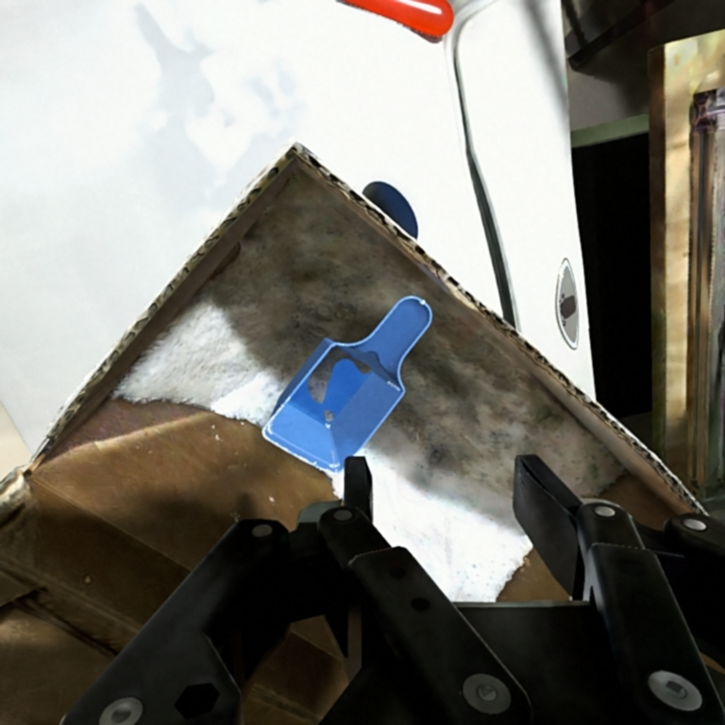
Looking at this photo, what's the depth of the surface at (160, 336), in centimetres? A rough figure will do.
25
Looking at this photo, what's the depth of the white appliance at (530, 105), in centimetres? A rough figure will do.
44
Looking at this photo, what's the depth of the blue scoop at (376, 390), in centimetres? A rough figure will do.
35
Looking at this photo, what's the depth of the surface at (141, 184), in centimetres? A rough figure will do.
38
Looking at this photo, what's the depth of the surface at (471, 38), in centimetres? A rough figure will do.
39
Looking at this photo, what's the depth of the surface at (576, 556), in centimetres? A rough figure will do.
12
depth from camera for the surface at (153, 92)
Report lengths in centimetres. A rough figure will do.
36
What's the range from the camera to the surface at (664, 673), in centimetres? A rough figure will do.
7
